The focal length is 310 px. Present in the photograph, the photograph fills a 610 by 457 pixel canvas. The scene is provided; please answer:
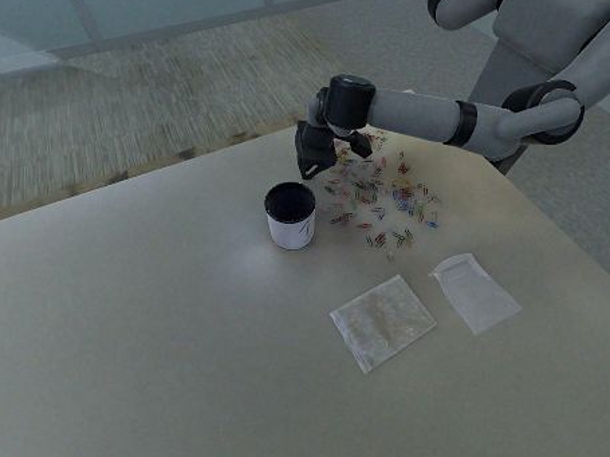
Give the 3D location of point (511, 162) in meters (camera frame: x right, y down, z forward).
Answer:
(0.678, -0.222, 0.972)

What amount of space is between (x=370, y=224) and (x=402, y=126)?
9.26 inches

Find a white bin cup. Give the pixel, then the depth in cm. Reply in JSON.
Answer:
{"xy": [286, 233], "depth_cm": 53.4}

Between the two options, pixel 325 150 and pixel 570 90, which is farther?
pixel 325 150

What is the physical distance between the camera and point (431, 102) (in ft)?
1.306

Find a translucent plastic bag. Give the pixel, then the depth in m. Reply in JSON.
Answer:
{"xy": [477, 291], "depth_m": 0.516}

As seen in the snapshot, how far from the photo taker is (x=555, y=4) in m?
0.506

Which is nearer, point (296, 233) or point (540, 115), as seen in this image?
point (540, 115)

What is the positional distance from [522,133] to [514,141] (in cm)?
1.9

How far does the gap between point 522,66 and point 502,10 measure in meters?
0.126

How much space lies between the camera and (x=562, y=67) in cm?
54.9

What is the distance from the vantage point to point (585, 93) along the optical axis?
0.390 m

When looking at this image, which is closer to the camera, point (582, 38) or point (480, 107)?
point (480, 107)

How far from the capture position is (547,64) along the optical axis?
563mm

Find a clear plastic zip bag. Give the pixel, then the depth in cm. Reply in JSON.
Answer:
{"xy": [388, 315], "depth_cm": 52.5}

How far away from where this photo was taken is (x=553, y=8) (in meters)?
0.512

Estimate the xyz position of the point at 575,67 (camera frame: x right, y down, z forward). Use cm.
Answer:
(38.3, -22.9, 40.1)

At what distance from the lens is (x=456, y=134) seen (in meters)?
0.409

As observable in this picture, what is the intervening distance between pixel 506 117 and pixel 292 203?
36.7 cm

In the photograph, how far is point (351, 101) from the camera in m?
0.387
